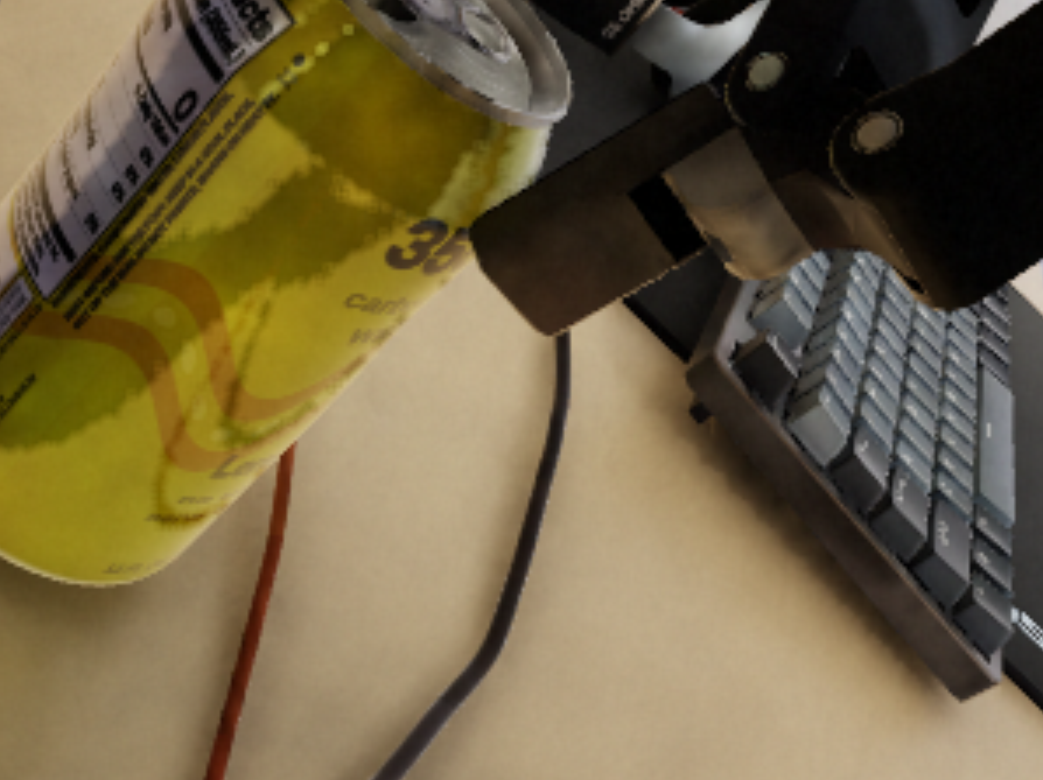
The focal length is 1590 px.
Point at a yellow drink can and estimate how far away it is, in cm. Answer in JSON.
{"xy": [330, 197], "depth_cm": 22.5}
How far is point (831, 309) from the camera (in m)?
0.551
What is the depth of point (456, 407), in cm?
41.6
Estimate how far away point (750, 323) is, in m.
0.520
